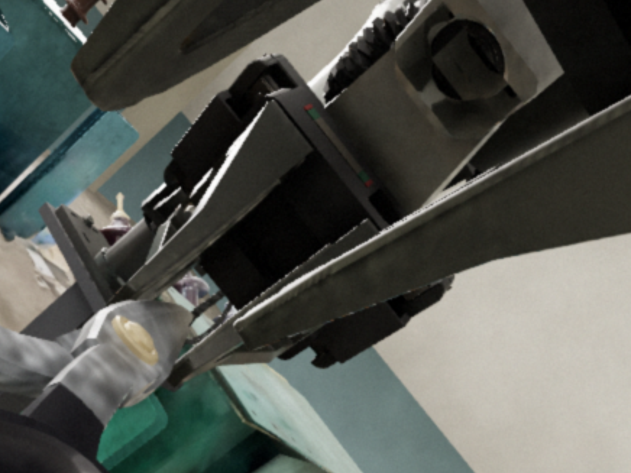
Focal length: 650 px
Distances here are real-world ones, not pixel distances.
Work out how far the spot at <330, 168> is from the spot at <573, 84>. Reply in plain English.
Best guess: 8.9 cm.
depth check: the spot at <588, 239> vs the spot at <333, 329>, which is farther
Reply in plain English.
That's the spot at <333, 329>.
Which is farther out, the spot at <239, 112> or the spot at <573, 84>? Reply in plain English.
The spot at <239, 112> is deeper.
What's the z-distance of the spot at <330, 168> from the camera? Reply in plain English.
Roughly 21.7 cm.
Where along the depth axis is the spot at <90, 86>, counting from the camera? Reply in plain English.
Estimated at 9.3 cm.
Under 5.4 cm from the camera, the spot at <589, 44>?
no
